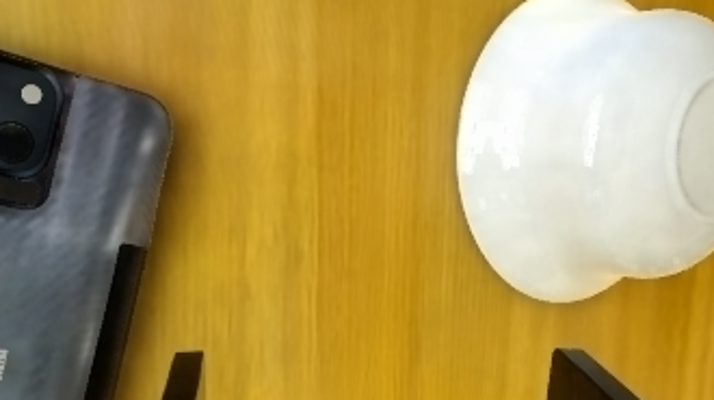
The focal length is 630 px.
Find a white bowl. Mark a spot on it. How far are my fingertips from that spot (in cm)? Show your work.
Where the fingertips would meet: at (367, 362), depth: about 17.1 cm
White bowl: at (652, 152), depth: about 23.1 cm
Ahead = object depth - fingertip depth = 23.1 - 17.1 = 6.0 cm
Right of the fingertips: about 11.3 cm
Down from the fingertips: about -6.6 cm
Total distance = sqrt(ahead^2 + right^2 + down^2) = sqrt(6.0^2 + 11.3^2 + (-6.6)^2) = 14.4 cm
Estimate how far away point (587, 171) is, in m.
0.237
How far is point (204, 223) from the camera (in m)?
0.225
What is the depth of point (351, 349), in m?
0.260
